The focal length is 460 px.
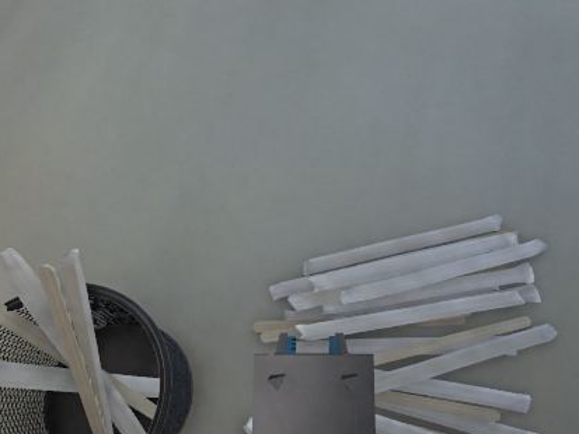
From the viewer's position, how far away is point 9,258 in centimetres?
19.2

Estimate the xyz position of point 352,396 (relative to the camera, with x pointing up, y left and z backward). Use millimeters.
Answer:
(-40, -14, -103)

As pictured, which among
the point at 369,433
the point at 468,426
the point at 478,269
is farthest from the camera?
the point at 478,269

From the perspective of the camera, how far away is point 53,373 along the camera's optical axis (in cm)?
22.4

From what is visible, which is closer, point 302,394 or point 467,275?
point 302,394

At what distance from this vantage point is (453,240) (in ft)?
1.07

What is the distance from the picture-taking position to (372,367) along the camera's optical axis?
104mm

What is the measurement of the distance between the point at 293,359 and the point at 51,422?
0.23 metres

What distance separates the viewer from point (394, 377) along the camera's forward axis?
0.29 metres

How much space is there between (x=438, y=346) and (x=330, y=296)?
0.08m

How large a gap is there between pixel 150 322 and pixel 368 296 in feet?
0.49

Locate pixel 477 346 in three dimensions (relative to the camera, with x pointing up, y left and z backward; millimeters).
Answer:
(-84, -121, -295)

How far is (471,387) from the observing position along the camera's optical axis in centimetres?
28.8

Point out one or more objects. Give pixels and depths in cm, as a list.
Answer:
- white wrapped stick [70,286]: 19.8 cm
- black mesh cup [140,343]: 29.2 cm

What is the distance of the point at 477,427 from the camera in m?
0.28

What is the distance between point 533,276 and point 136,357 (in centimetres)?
26.7

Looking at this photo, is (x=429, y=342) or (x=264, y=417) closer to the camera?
(x=264, y=417)

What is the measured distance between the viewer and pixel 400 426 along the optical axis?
0.906ft
